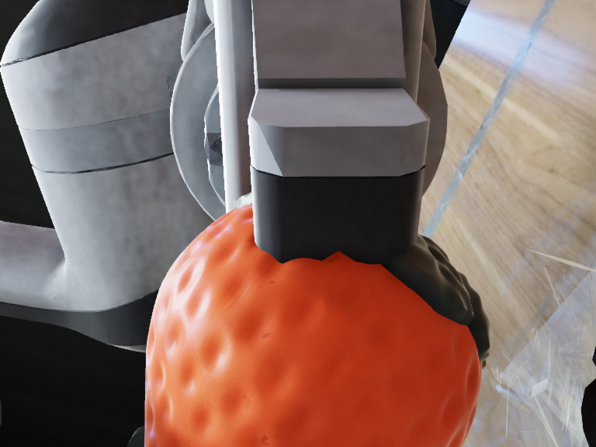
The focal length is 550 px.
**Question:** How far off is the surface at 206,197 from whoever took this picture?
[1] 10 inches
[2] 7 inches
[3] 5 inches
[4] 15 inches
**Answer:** 2

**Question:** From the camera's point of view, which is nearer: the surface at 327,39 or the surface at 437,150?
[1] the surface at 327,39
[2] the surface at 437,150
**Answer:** 1

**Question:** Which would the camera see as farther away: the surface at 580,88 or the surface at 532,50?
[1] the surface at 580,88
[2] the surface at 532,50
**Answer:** 2

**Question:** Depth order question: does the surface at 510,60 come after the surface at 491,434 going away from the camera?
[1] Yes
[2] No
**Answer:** 1

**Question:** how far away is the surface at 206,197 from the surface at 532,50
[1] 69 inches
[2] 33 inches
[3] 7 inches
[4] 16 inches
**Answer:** 4

